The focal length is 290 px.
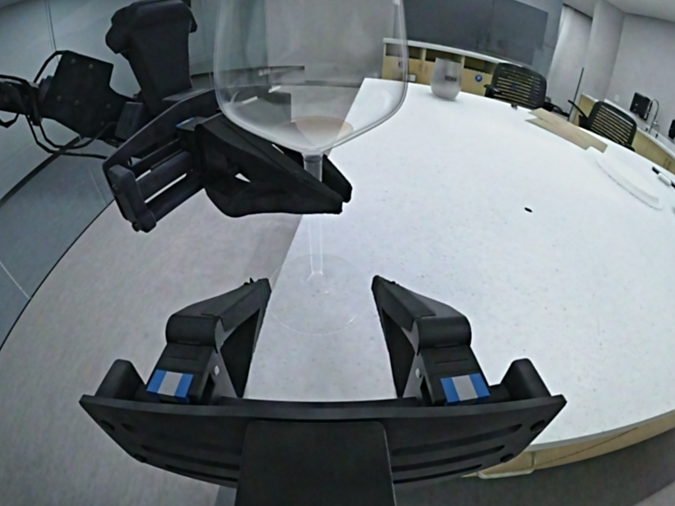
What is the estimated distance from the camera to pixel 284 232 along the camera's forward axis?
1663 millimetres

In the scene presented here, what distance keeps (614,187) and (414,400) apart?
0.679 meters

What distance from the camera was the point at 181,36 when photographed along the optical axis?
14.3 centimetres

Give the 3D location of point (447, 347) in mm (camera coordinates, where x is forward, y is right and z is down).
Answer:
(84, 34, 30)

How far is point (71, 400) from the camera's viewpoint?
0.829m

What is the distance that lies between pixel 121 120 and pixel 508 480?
4.445ft

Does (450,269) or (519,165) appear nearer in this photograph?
(450,269)

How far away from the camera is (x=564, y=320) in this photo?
199mm

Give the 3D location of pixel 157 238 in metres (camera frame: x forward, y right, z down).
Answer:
(1.613, -1.142, -0.092)

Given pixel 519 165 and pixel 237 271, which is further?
pixel 237 271

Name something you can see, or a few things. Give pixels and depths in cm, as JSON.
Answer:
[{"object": "metal mug", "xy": [444, 71], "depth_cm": 62.2}, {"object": "black seat", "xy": [490, 92], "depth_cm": 152.7}, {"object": "white plate", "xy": [620, 171], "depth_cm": 44.5}, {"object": "brown paper packet", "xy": [552, 117], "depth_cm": 74.3}]

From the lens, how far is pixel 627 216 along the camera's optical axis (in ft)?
1.097

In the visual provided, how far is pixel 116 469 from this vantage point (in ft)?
2.225

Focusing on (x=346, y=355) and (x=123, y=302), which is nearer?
(x=346, y=355)

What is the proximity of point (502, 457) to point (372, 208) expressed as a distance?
0.845 ft

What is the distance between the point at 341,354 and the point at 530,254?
8.62 inches

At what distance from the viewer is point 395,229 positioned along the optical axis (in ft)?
0.911

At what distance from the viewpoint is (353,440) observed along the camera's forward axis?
0.156 feet
